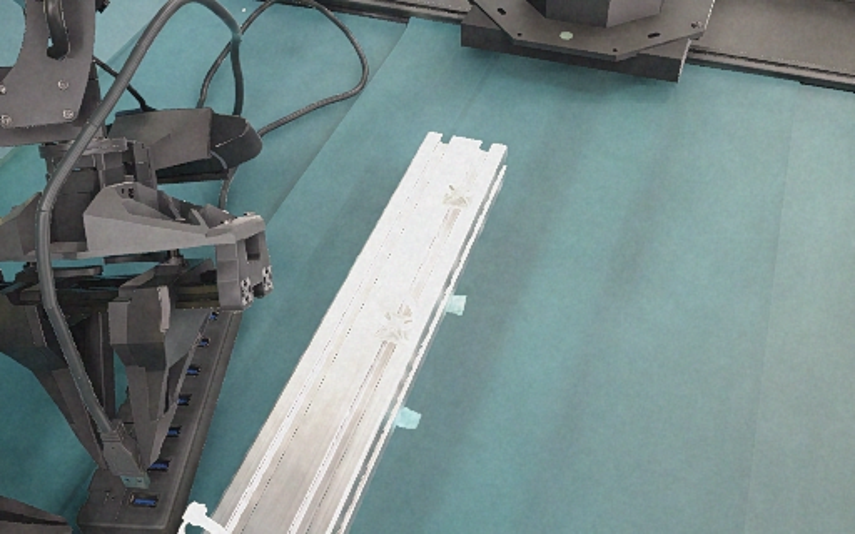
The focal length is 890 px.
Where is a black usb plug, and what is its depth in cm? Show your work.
Pixel: (119, 448)
Endpoints: (106, 461), (138, 450)
Apparent size = √((138 - 106)² + (461 - 450)²) = 34 px
Actual size ≈ 1.7 cm
Distance from the camera = focal length · actual size / apparent size = 890 · 1.7 / 34 = 44.5 cm
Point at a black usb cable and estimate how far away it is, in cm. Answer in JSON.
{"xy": [79, 377], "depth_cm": 38.2}
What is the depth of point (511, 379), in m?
0.528
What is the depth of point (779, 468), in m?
0.480
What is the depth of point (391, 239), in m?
0.586
